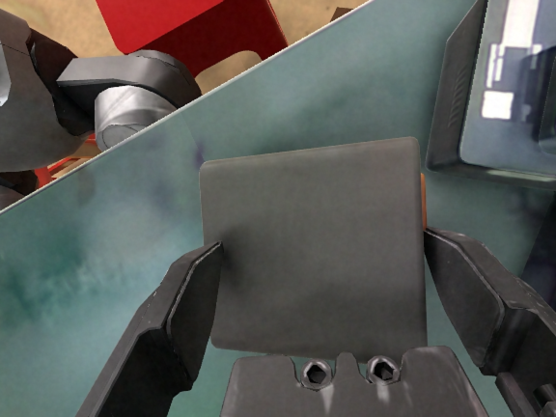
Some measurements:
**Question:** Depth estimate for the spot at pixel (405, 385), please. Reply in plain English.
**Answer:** Depth: 1.5 in.

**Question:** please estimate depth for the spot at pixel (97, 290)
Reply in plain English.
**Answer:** I'd say 8.1 in.

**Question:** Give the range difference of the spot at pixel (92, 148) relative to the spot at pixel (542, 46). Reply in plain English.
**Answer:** Around 27.6 in deeper.

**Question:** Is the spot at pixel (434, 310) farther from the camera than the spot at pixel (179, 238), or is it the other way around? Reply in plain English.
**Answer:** The spot at pixel (179, 238).

